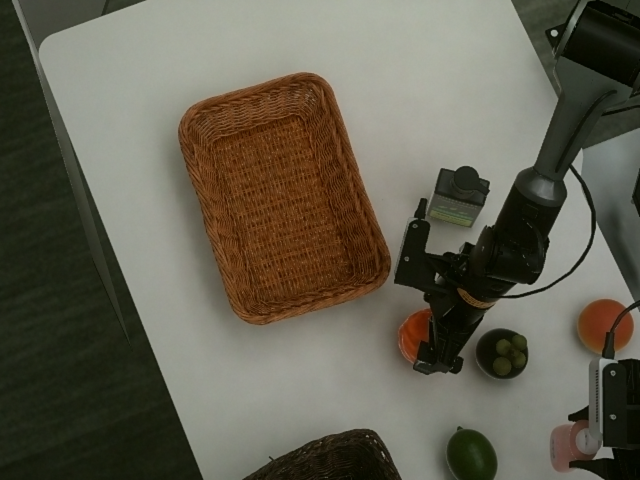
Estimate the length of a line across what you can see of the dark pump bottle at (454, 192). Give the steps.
Physical span ~ 6.4 cm
Opposite edges: (434, 186), (484, 203)
Span in pixels = sqrt((484 - 434)**2 + (203 - 186)**2) = 53 px
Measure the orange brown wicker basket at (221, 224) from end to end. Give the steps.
Physical span ~ 29.8 cm
Opposite edges: (247, 87), (319, 309)
Span in pixels = sqrt((319 - 247)**2 + (309 - 87)**2) = 233 px
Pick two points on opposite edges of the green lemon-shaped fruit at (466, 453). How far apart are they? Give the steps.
Physical span ~ 5.9 cm
Opposite edges: (446, 453), (495, 453)
Span in pixels = 495 - 446 = 49 px
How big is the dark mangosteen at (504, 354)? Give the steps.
Physical span ~ 6.5 cm
Opposite edges: (475, 354), (529, 354)
Span in pixels = 529 - 475 = 54 px
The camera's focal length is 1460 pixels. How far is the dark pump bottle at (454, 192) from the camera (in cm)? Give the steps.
Distance = focal length * physical span / span in pixels = 1460 * 6.4 / 53 = 176.3 cm
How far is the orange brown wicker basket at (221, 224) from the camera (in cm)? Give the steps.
Distance = focal length * physical span / span in pixels = 1460 * 29.8 / 233 = 186.7 cm
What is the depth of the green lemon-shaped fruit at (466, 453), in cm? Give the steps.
Distance = focal length * physical span / span in pixels = 1460 * 5.9 / 49 = 175.8 cm
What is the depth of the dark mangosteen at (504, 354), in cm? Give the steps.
Distance = focal length * physical span / span in pixels = 1460 * 6.5 / 54 = 175.7 cm
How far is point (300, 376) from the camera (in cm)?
180.2
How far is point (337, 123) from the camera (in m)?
1.811
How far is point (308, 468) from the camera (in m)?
1.713
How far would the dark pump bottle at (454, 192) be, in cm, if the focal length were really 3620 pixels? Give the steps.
Distance = focal length * physical span / span in pixels = 3620 * 6.4 / 53 = 437.1 cm
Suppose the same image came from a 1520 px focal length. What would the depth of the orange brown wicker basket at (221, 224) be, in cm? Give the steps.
Distance = focal length * physical span / span in pixels = 1520 * 29.8 / 233 = 194.4 cm
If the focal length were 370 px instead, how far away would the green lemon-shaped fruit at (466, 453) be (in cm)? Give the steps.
Distance = focal length * physical span / span in pixels = 370 * 5.9 / 49 = 44.6 cm
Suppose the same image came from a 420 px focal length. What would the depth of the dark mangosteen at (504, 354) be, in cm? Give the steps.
Distance = focal length * physical span / span in pixels = 420 * 6.5 / 54 = 50.6 cm
